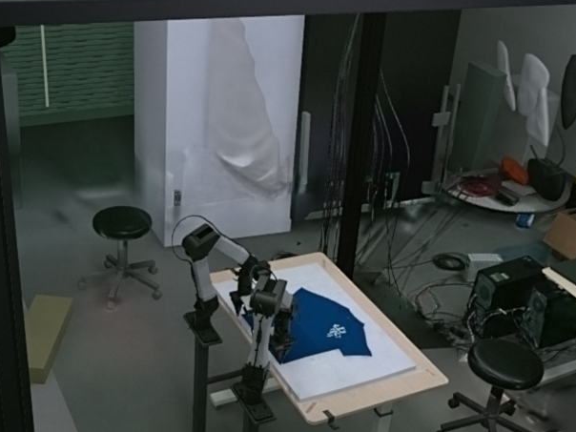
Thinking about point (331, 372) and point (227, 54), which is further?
point (227, 54)

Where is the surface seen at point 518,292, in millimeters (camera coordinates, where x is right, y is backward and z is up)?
(1203, -4450, -399)

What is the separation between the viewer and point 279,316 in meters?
3.031

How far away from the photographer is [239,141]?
16.036 feet

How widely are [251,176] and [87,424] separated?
1.871m

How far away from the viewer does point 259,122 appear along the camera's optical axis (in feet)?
16.110

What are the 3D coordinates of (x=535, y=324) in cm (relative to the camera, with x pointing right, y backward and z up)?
(129.2, -444.5, -56.8)

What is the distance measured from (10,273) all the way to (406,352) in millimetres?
2070

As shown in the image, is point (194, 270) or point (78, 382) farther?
point (78, 382)

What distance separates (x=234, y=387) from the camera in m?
2.948

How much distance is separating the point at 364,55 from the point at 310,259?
0.979m

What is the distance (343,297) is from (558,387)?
1.386 meters

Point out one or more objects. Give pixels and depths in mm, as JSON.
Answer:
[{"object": "white mat", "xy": [340, 373], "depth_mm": 3108}]

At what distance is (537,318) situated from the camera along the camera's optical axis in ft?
14.506

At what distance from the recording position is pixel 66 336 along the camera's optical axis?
14.000ft

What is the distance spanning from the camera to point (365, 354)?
3213mm

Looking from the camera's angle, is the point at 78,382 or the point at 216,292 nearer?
the point at 216,292

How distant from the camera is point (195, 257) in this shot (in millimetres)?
3029
